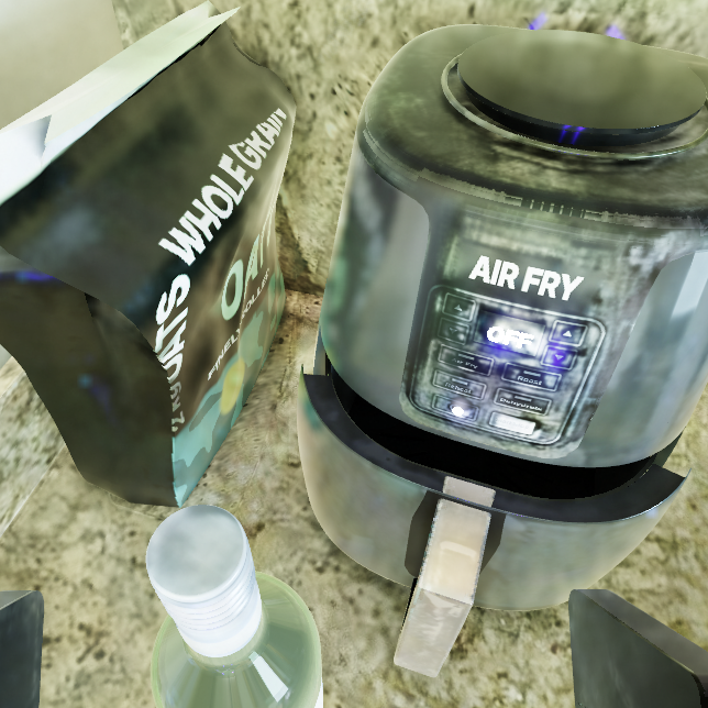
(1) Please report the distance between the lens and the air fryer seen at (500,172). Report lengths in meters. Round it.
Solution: roughly 0.28 m
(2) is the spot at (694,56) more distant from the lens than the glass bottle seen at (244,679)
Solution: yes
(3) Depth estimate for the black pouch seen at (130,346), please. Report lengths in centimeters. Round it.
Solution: roughly 40 cm
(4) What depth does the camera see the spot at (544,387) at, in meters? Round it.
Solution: roughly 0.32 m
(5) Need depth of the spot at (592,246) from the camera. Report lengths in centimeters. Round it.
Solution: roughly 27 cm
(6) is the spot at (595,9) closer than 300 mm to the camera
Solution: no
